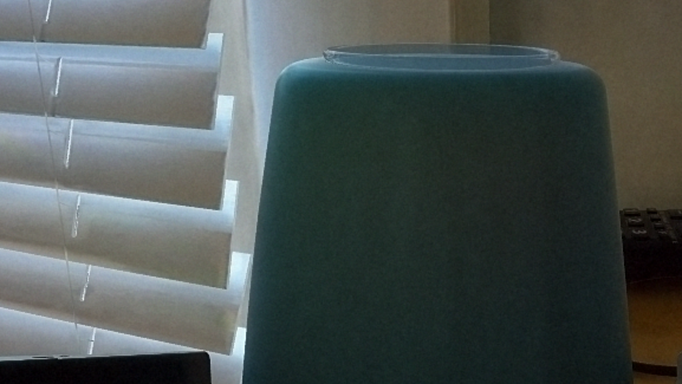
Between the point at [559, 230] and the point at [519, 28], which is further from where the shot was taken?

point at [519, 28]

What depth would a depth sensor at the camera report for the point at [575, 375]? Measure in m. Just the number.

0.142

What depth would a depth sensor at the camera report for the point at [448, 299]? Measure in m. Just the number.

0.136

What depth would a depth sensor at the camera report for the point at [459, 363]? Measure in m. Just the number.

0.137

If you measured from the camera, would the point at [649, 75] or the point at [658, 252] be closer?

point at [658, 252]

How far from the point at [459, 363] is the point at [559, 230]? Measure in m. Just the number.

0.025

